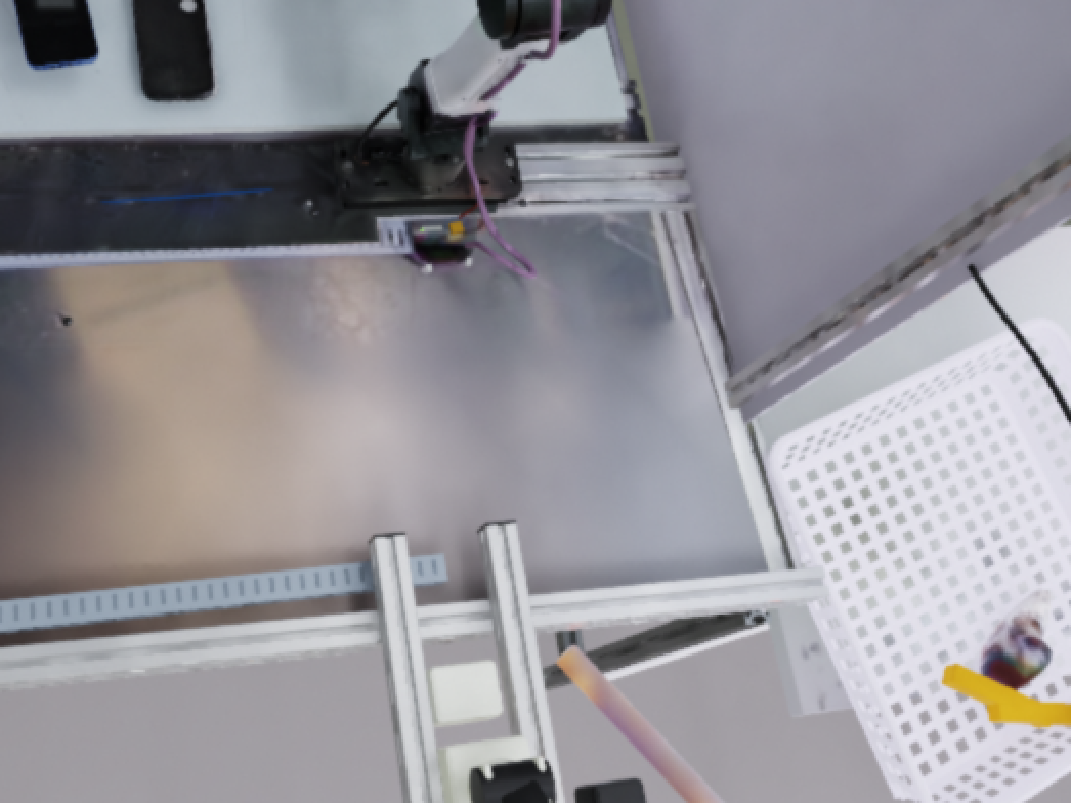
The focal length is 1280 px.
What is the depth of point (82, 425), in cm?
120.8
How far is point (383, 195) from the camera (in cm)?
132.6
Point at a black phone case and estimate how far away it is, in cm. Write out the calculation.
Position in the image: (162, 50)
Opposite edges: (137, 40), (208, 32)
Size in pixels = sqrt((208 - 137)^2 + (40 - 32)^2) = 71 px
Physical size ≈ 7.6 cm
Depth = focal length * physical size / size in pixels = 1280 * 7.6 / 71 = 137.0 cm
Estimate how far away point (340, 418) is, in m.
1.265
